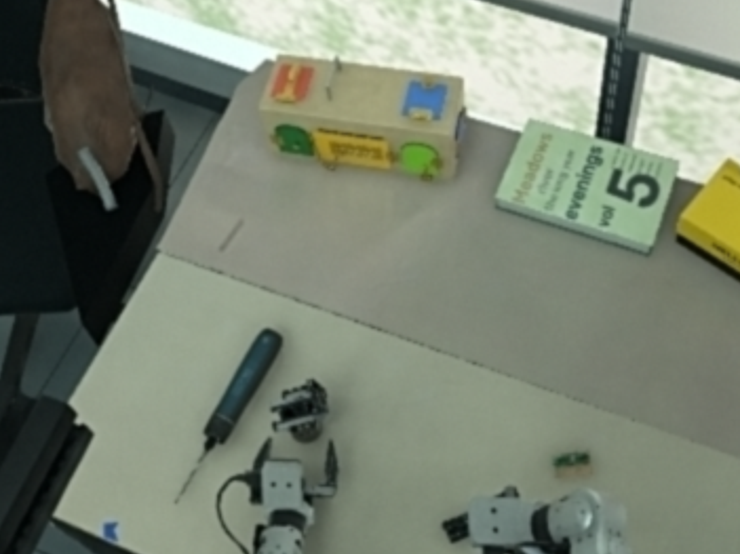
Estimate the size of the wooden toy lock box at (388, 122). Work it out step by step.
Physical size ≈ 32.1 cm
Edges: (261, 100), (463, 135)
Size in pixels = √((463 − 261)² + (135 − 100)²) = 205 px
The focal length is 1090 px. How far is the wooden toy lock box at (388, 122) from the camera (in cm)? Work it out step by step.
Distance from the camera = focal length × physical size / size in pixels = 1090 × 32.1 / 205 = 170.7 cm
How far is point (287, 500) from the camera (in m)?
1.363
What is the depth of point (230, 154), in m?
1.812
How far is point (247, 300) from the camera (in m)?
1.654
